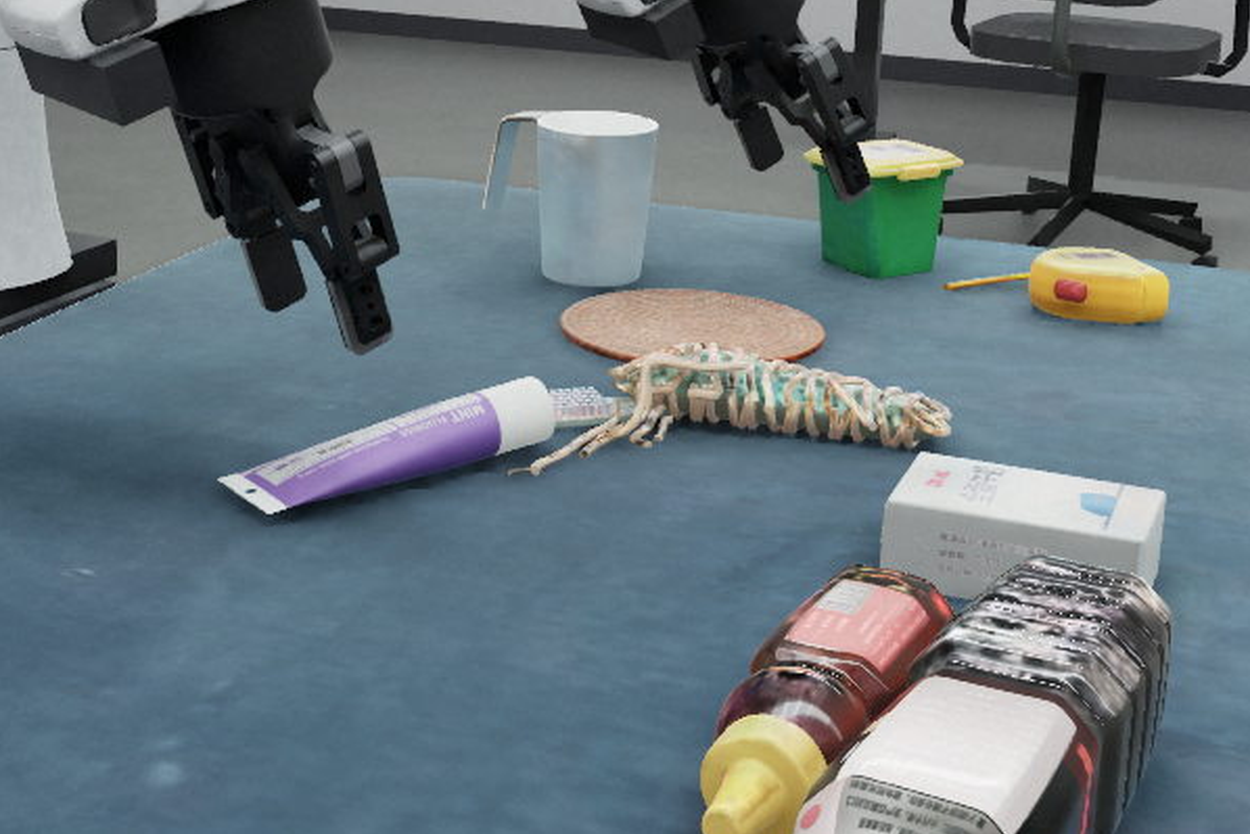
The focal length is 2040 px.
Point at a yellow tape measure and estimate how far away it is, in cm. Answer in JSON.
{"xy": [1098, 279], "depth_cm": 126.0}
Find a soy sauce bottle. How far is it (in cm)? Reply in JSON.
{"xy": [1060, 709], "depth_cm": 61.7}
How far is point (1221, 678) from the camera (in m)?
0.79
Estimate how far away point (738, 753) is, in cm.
64.1
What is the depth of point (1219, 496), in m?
0.98
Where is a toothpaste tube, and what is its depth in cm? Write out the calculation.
Position in the image: (423, 448)
Endpoints: (244, 497), (499, 419)
Apparent size = √((499 − 244)² + (497 − 419)²) = 267 px
Physical size ≈ 13.0 cm
Distance from the camera = focal length × physical size ÷ apparent size = 2040 × 13.0 ÷ 267 = 99.3 cm
